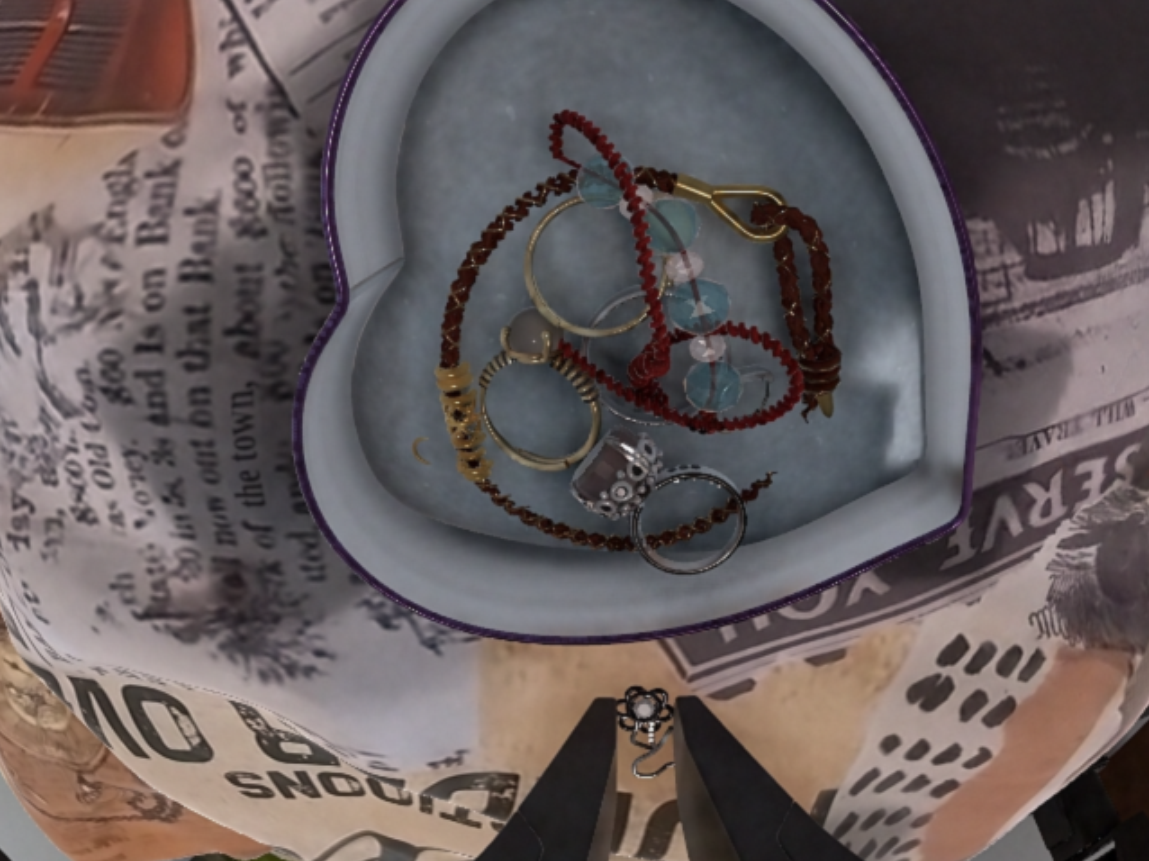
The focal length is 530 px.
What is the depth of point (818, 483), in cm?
8.7
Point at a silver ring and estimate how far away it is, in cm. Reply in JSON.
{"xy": [597, 478], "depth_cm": 7.7}
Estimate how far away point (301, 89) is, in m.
0.063
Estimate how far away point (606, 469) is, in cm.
7.6
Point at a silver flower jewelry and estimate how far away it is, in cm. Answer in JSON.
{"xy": [647, 708], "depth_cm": 8.8}
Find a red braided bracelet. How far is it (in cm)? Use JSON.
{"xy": [818, 389], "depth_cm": 7.3}
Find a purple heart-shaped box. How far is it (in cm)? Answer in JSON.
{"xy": [479, 593], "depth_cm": 9.5}
